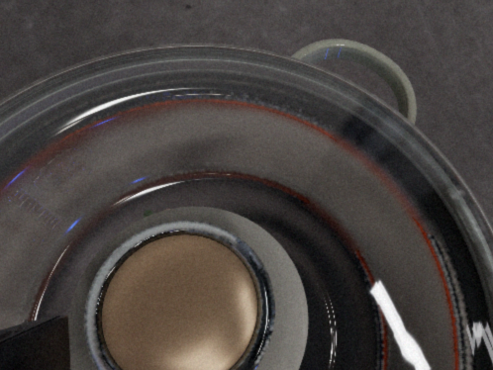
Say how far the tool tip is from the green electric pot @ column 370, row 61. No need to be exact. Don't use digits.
Eighteen centimetres
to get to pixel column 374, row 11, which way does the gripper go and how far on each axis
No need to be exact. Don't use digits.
Right by seven centimetres, up by thirteen centimetres, forward by thirty-four centimetres
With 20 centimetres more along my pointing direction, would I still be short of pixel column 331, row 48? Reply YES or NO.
NO
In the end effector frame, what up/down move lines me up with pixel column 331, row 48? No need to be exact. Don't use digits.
Up by eight centimetres
